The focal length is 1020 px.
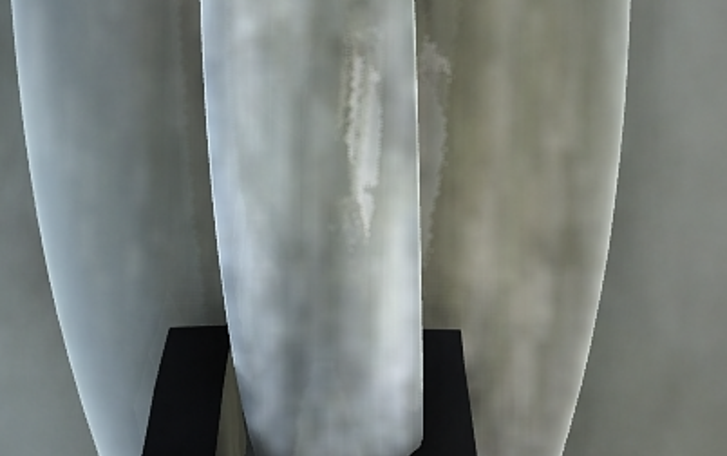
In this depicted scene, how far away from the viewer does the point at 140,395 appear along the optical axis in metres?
0.133

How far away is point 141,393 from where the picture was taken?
5.24 inches

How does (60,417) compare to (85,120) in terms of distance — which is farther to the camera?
(60,417)

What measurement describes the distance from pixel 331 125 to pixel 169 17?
0.165ft

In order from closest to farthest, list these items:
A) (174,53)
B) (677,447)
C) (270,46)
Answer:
1. (270,46)
2. (174,53)
3. (677,447)

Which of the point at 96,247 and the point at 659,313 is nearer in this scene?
the point at 96,247

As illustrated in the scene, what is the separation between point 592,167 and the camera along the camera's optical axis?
0.450 ft

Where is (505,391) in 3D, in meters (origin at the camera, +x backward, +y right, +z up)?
(-0.133, 0.019, -0.021)

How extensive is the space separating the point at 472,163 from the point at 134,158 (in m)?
0.041

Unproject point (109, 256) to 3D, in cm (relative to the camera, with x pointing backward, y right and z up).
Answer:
(-13.0, -3.3, -0.4)

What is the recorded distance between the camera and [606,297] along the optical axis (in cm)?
20.5

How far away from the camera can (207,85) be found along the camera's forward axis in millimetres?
79

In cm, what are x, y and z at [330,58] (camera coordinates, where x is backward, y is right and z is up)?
(-7.6, -0.3, 1.3)

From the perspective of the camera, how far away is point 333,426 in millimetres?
89

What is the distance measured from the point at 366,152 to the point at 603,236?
7.6 centimetres

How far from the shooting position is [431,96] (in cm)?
11.9

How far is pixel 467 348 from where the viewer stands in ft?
0.420

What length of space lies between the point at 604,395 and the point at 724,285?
1.27 inches

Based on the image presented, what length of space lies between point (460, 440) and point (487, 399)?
0.034 m

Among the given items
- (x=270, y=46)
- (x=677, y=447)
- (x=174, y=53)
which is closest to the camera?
(x=270, y=46)

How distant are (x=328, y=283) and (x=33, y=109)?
7.5cm

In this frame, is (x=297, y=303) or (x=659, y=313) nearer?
(x=297, y=303)

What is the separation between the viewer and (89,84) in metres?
0.126
